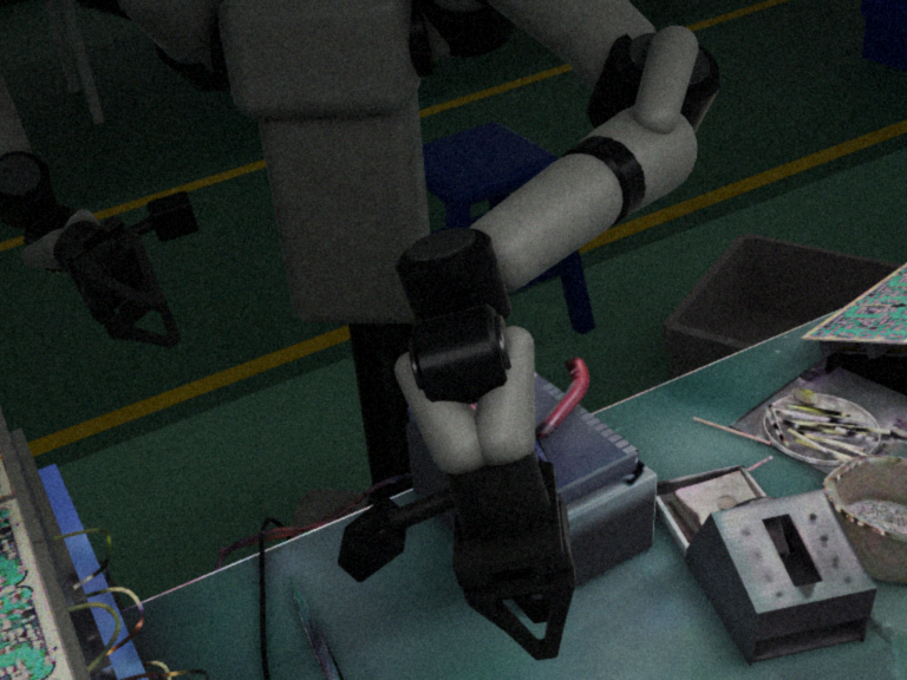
The estimated depth of the soldering iron holder at pixel (782, 547) from the camera is 0.760 m.
The vector from the soldering iron cord at pixel (261, 567) to the circuit board at pixel (850, 326) has a length of 0.575 m.
To fit around the soldering iron holder at pixel (782, 547), the fingers should spread 0.114 m.
